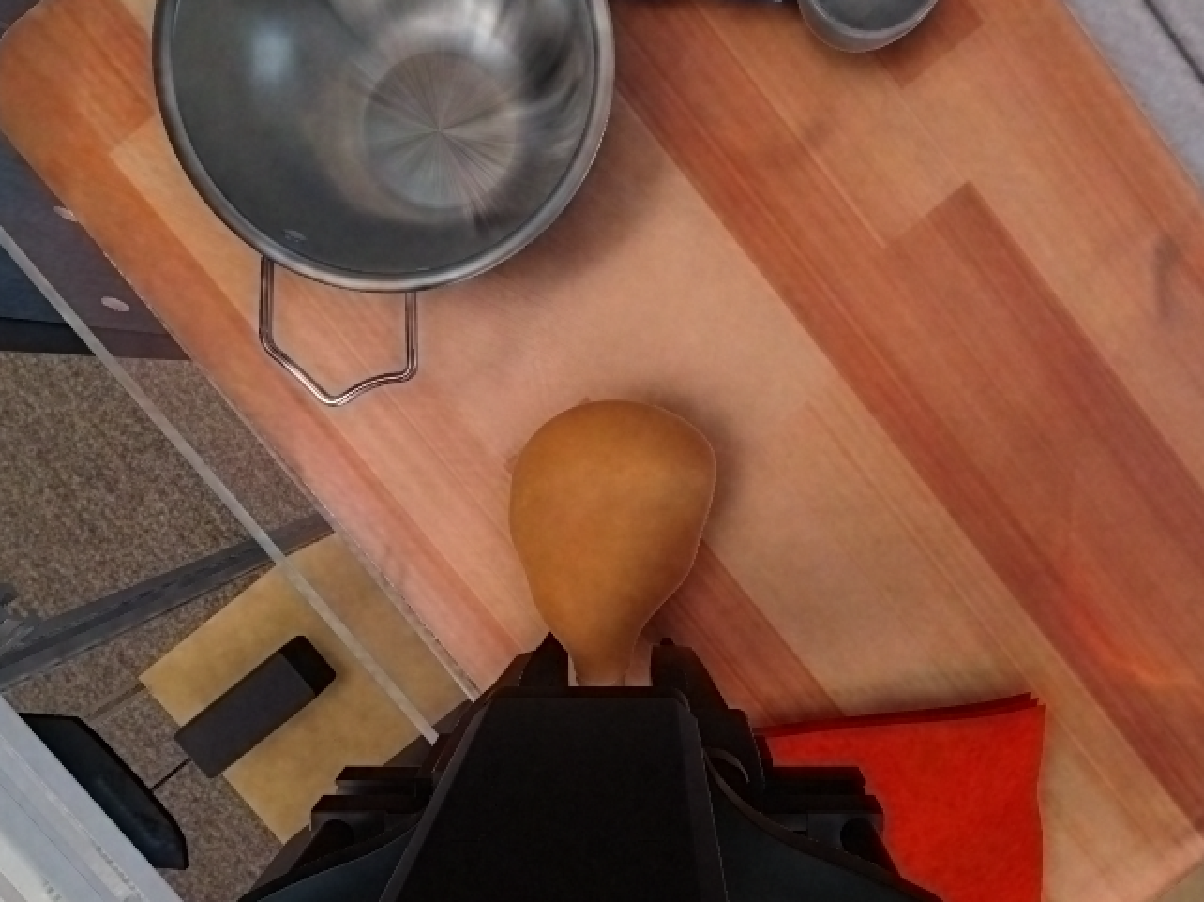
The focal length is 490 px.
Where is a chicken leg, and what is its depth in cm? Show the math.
Location: (612, 526)
Edge pixels: (564, 648), (636, 401)
Size in pixels = √((636 − 564)² + (648 − 401)²) = 257 px
True size ≈ 5.7 cm
Distance = focal length × true size / size in pixels = 490 × 5.7 / 257 = 10.9 cm
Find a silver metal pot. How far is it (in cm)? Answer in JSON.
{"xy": [422, 0], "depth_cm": 12.8}
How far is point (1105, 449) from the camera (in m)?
0.138
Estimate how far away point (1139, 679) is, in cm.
14.1
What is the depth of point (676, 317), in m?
0.136
